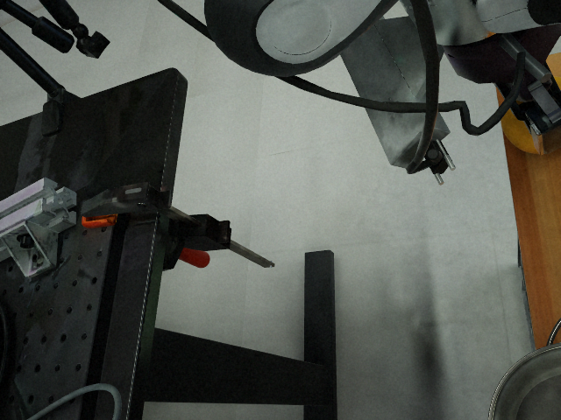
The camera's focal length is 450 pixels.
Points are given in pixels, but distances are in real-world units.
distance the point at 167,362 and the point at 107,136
My estimate is 26.9 centimetres.
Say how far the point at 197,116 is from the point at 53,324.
Roughly 118.5 centimetres in a straight line.
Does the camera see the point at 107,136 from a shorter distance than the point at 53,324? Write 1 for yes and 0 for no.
0
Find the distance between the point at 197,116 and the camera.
152.4 centimetres from the camera.
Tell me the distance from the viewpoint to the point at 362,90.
Depth: 33.1 centimetres.
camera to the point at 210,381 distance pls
58.6 centimetres or so.
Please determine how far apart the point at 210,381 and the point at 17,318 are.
Around 24.9 centimetres, point to point.
